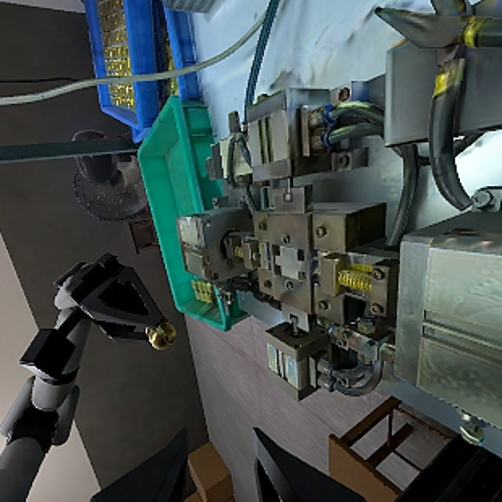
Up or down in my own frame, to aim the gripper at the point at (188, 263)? Up
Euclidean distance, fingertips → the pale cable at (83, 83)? 38.5 centimetres
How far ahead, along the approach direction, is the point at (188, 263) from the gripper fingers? 29.8 centimetres
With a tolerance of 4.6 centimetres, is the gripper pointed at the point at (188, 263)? No
